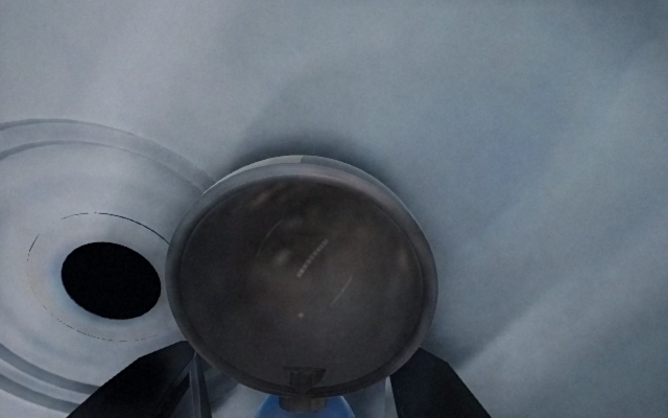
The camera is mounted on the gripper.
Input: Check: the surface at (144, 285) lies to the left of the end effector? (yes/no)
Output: Yes
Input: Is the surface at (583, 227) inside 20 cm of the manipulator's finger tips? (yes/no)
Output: Yes
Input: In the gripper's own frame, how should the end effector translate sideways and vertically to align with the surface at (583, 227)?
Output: 5.7 cm right, 3.3 cm up
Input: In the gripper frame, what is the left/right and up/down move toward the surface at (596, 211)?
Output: 5.8 cm right, 3.6 cm up
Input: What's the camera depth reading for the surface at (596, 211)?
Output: 7.2 cm
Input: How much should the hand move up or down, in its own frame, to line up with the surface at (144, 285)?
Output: 1.3 cm up
